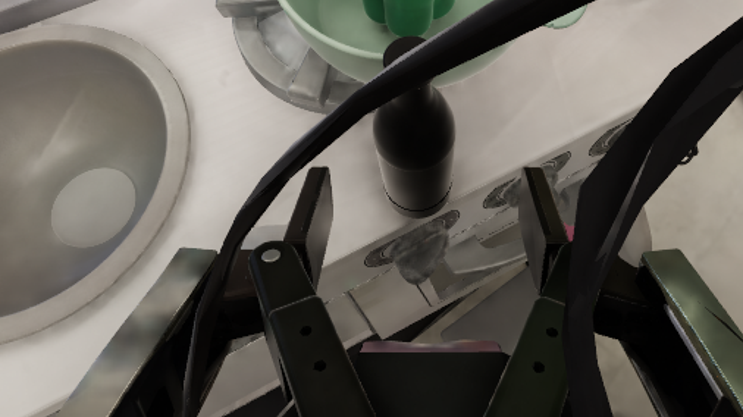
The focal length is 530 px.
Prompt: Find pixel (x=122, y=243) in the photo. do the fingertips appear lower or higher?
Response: higher

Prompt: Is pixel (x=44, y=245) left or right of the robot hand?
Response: left

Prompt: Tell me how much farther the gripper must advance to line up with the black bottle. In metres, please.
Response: 0.011m

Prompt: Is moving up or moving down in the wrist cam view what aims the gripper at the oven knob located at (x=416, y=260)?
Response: down

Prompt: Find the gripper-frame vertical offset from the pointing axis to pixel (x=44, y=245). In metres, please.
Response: 0.103m down

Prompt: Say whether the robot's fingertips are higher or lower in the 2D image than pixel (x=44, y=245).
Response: higher

